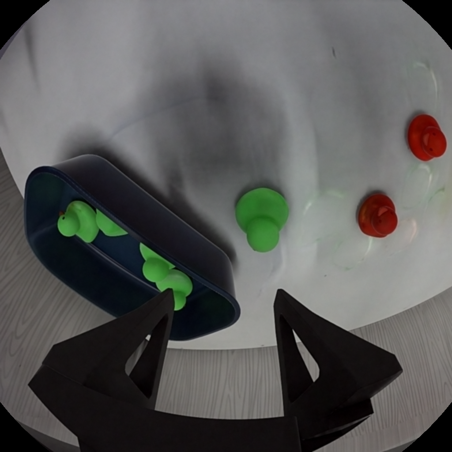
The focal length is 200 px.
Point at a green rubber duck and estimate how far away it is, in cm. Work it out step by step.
Location: (259, 217)
Edge pixels: (249, 244), (271, 189)
Apparent size = √((271 − 249)² + (244 − 189)²) = 59 px
Actual size ≈ 4.9 cm
Distance = focal length × actual size ÷ apparent size = 200 × 4.9 ÷ 59 = 16.6 cm
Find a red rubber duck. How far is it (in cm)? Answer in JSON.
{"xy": [419, 137], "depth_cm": 10.4}
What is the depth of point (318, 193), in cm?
17.1
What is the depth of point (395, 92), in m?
0.101
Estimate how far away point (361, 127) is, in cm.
12.8
